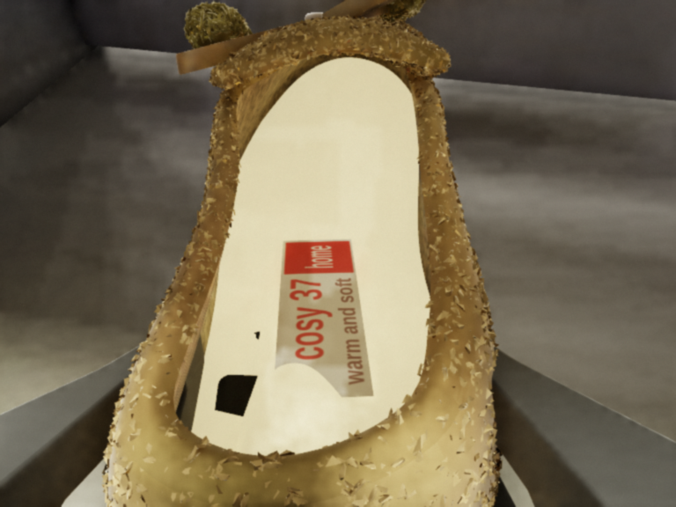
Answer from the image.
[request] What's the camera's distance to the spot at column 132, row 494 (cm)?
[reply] 6.1
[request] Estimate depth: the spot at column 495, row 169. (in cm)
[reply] 22.5
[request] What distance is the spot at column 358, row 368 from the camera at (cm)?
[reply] 13.2
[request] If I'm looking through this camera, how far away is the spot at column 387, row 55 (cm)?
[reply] 12.9
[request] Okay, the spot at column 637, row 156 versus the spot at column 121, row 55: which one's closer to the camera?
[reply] spot at column 637, row 156
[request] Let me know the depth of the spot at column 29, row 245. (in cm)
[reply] 18.8
